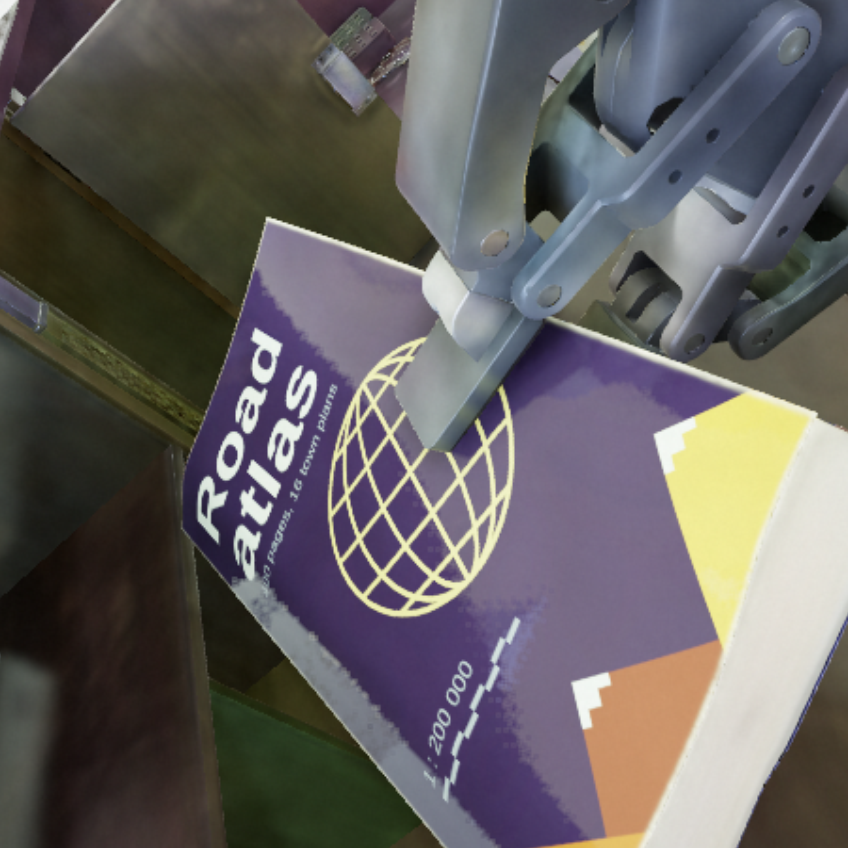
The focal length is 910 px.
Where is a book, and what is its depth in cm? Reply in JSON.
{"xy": [485, 668], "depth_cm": 17.3}
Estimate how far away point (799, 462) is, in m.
0.135
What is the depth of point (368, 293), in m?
0.233
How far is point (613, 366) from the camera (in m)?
0.170
